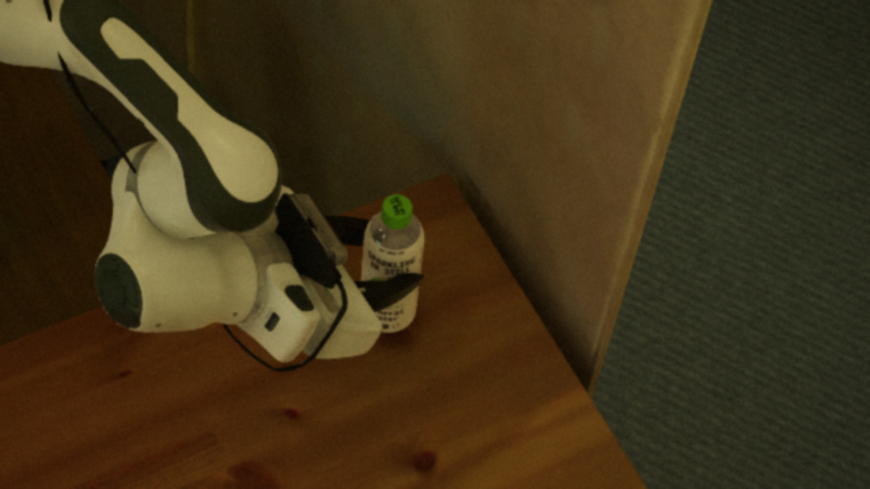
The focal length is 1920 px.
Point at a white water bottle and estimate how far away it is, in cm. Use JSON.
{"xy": [396, 251], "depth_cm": 190.3}
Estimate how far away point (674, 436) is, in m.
2.843
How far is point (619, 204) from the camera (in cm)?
185.7
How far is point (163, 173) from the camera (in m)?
1.708
